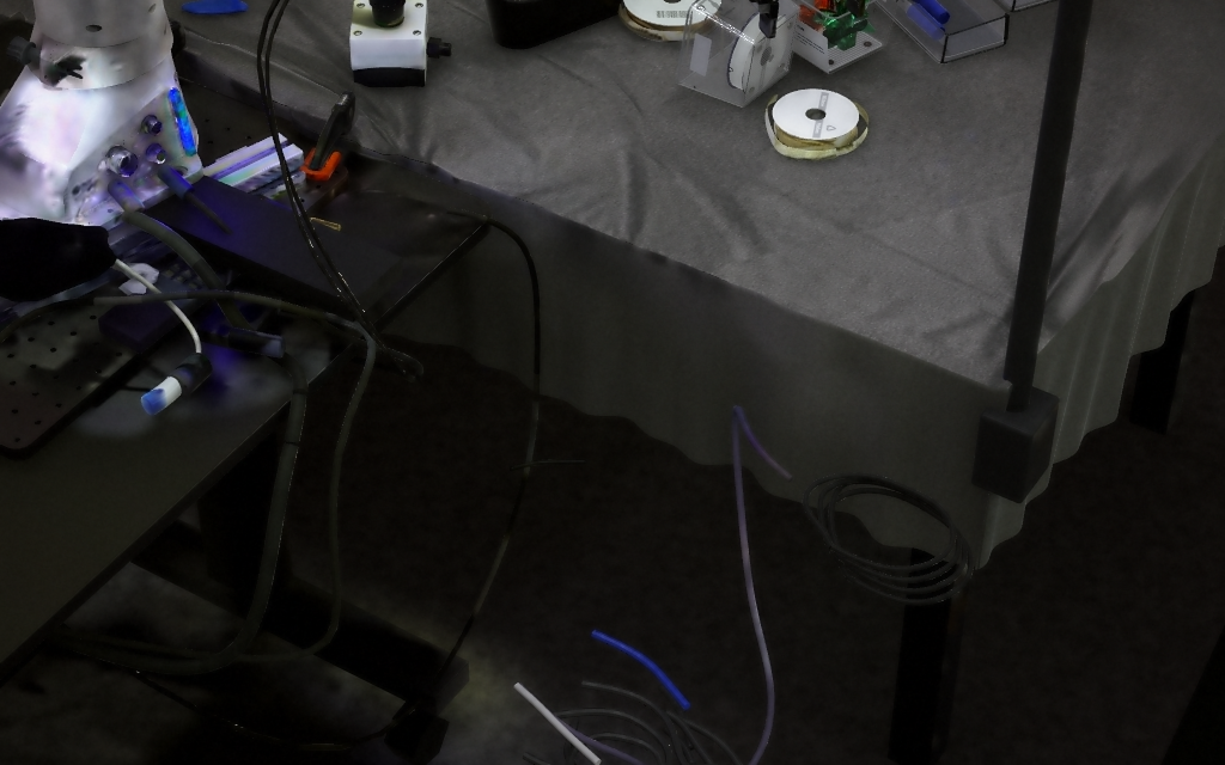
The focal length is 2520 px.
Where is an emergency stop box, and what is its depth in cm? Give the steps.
Pixel: (386, 56)
Edge pixels: (350, 43), (452, 43)
Size in pixels = 452 - 350 = 102 px
Actual size ≈ 10.5 cm
Distance = focal length × actual size / size in pixels = 2520 × 10.5 / 102 = 259.4 cm
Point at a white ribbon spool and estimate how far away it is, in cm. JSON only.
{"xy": [829, 134], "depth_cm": 238.5}
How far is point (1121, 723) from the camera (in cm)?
280.9
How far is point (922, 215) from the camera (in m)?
2.326
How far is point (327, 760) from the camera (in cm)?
276.6
